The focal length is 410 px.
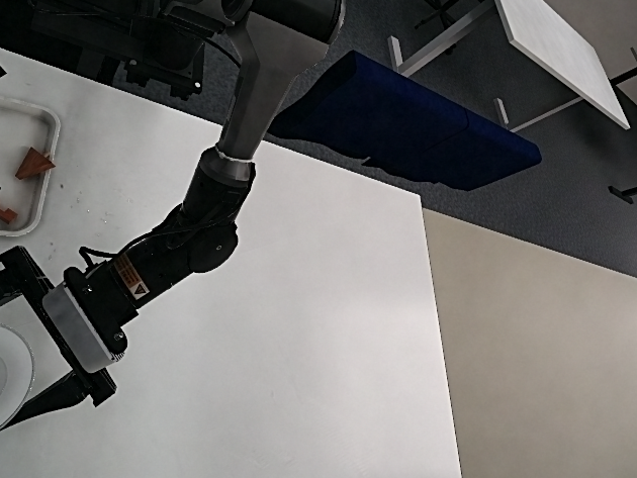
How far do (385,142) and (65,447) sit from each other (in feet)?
2.708

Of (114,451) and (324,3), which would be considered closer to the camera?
(324,3)

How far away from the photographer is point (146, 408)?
518mm

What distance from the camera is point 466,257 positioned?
1.046 meters

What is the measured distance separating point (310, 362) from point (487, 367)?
49.1cm

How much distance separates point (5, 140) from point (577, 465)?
1.335 m

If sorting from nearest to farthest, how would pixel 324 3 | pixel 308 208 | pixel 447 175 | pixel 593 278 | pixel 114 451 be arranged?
pixel 324 3, pixel 114 451, pixel 308 208, pixel 447 175, pixel 593 278

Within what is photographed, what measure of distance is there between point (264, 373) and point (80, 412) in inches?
9.31

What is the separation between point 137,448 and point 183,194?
32.5cm

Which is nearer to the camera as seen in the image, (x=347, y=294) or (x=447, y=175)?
(x=347, y=294)

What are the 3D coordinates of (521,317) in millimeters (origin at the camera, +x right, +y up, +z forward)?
(529, -195, 1120)

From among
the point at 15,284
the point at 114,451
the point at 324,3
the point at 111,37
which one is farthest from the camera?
the point at 111,37

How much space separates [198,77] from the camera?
663 millimetres

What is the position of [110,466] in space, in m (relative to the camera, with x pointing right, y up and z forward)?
(-0.229, -0.244, 0.484)

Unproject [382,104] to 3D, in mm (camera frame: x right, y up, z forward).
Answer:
(136, 288, 832)

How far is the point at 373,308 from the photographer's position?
0.796 m

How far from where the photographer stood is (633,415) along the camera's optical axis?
1354 millimetres

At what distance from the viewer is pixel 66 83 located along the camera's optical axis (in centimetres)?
54.2

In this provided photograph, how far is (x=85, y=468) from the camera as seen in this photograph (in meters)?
0.469

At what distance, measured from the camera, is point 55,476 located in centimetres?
45.2

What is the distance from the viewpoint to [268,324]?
0.649 metres

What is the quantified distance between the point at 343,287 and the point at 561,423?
0.730 meters

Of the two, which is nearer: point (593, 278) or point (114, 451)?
point (114, 451)
